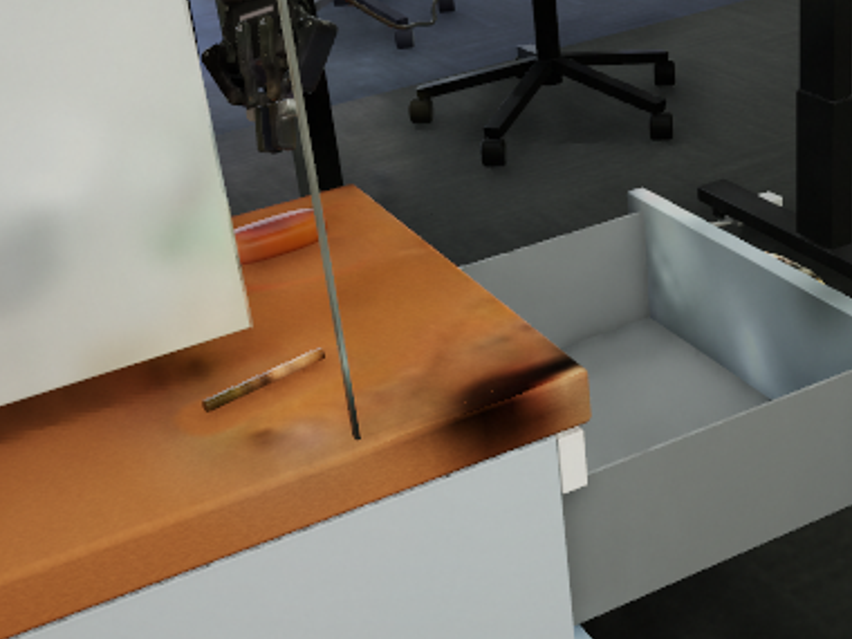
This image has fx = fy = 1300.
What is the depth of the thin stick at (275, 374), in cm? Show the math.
Actual span ≈ 8.6 cm
Edges: (202, 408), (323, 352)
Span in pixels = √((323 − 202)² + (408 − 352)²) = 133 px
Depth = focal length × actual span ÷ span in pixels = 1300 × 8.6 ÷ 133 = 84.1 cm
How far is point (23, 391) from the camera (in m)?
0.726
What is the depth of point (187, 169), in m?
0.725
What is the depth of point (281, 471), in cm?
71.5
